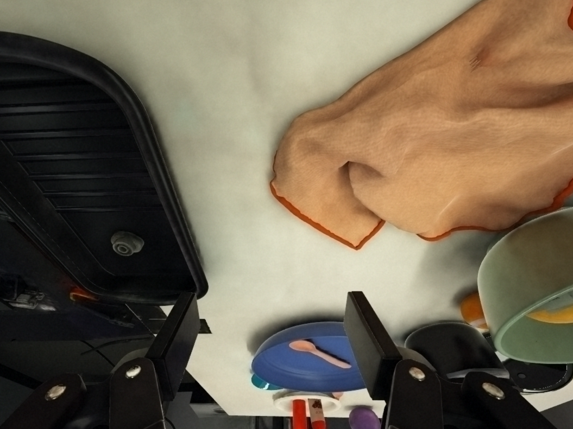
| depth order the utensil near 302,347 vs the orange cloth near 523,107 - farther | The utensil. |
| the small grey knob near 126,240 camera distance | 219 mm. |
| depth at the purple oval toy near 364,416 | 610 mm. |
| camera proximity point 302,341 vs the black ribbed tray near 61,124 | The black ribbed tray near 61,124. |
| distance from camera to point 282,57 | 155 mm. |
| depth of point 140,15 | 138 mm. |
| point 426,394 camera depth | 64 mm. |
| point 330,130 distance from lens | 145 mm. |
